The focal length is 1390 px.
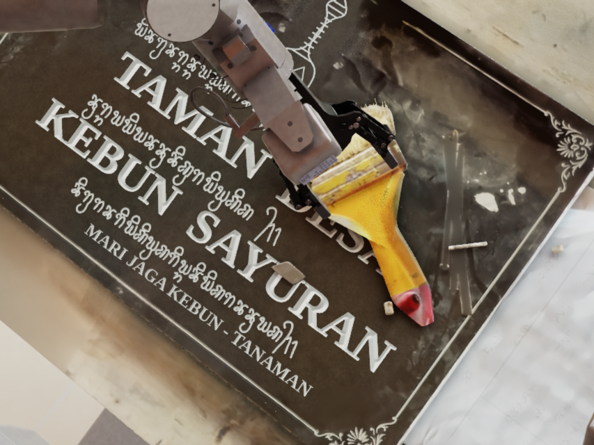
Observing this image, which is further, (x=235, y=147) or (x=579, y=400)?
(x=235, y=147)

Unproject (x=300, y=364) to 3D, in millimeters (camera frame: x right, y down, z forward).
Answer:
(3, 138, 1346)

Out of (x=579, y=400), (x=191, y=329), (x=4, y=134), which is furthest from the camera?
(x=4, y=134)

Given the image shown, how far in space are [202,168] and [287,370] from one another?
0.735ft

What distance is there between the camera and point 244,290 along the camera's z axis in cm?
137.3

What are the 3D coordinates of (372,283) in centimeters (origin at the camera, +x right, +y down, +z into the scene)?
(7.3, 5.9, 134.4)

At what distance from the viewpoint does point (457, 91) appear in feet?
4.46

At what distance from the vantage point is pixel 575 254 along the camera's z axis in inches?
51.97

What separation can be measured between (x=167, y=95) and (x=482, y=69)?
32.4 centimetres

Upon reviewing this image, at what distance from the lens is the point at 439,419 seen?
1.32m

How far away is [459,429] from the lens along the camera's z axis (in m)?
1.31

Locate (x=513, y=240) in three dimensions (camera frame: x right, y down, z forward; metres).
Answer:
(0.206, 0.018, 1.320)

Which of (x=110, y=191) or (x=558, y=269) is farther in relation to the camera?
(x=110, y=191)

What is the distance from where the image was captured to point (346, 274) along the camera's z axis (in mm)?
1352

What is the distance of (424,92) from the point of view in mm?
1369

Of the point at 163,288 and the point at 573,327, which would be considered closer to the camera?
the point at 573,327

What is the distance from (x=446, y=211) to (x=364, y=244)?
0.280ft

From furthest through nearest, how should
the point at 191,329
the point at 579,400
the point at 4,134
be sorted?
the point at 4,134 > the point at 191,329 > the point at 579,400

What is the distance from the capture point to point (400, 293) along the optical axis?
1328 millimetres

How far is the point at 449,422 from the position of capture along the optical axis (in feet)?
4.32

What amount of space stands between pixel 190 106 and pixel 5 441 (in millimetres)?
468

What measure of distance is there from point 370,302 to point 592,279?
21.1cm

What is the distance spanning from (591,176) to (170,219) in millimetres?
418
